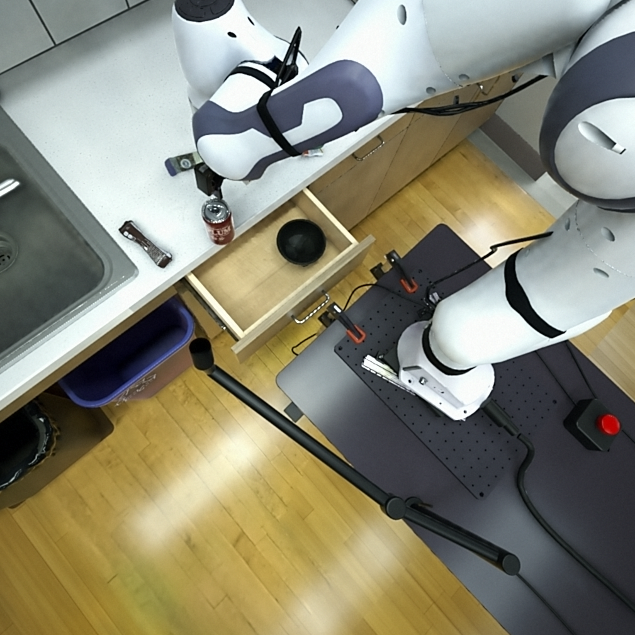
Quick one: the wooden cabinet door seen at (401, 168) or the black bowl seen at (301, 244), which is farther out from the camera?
the wooden cabinet door

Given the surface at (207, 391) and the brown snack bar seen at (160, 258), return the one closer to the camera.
the brown snack bar seen at (160, 258)

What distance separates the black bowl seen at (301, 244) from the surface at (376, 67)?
72 centimeters

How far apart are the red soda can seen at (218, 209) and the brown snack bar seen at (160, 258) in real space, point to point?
16 centimeters

